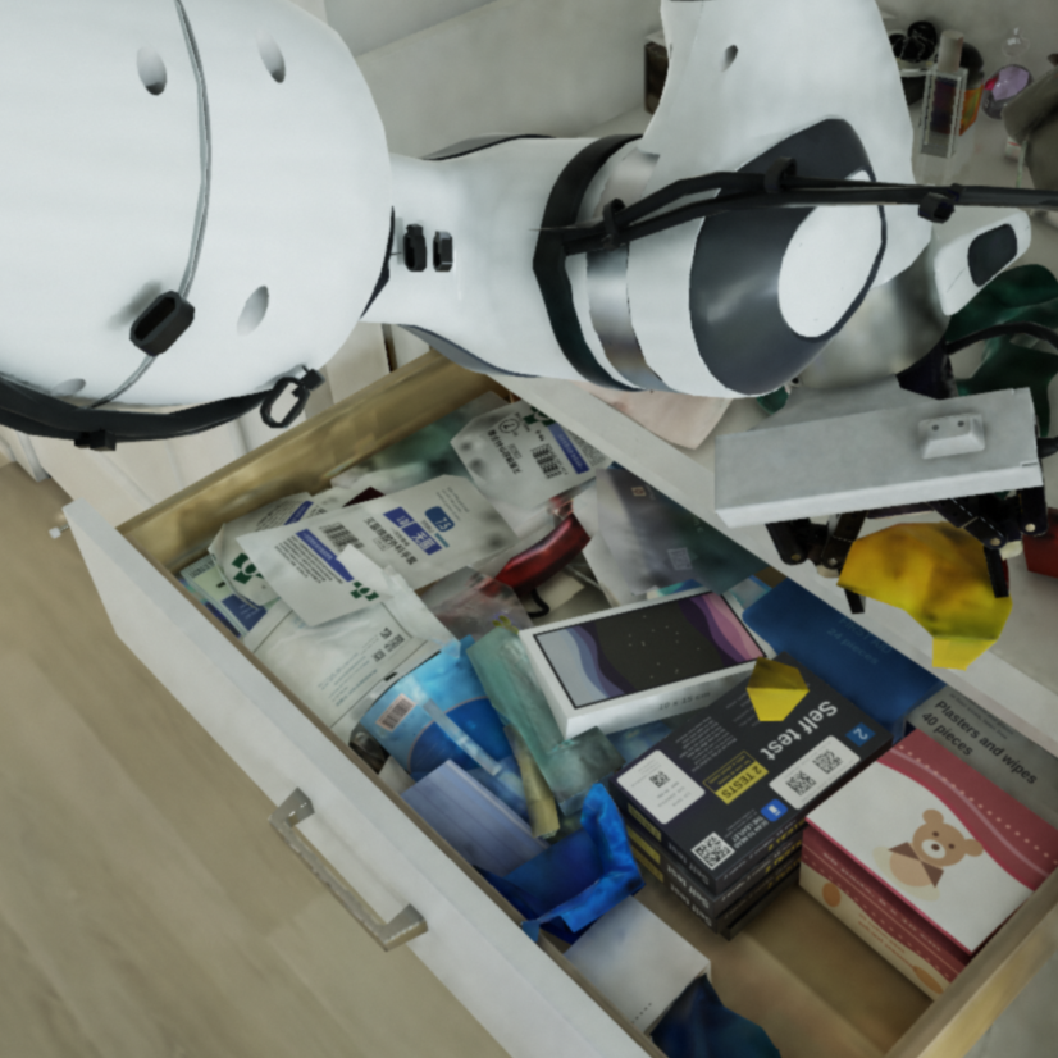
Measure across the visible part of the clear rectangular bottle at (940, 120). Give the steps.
True size ≈ 8.3 cm
Endpoints: (935, 156), (947, 73)
Size in the image = sqrt((947 - 935)^2 + (156 - 73)^2) = 84 px
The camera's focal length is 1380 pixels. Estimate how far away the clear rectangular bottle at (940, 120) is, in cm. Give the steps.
Distance from the camera = focal length * true size / size in the image = 1380 * 8.3 / 84 = 136.4 cm
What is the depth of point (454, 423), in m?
1.304
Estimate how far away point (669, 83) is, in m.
0.505
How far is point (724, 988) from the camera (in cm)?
92.3
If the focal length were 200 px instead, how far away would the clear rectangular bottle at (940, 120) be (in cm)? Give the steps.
Distance from the camera = focal length * true size / size in the image = 200 * 8.3 / 84 = 19.8 cm
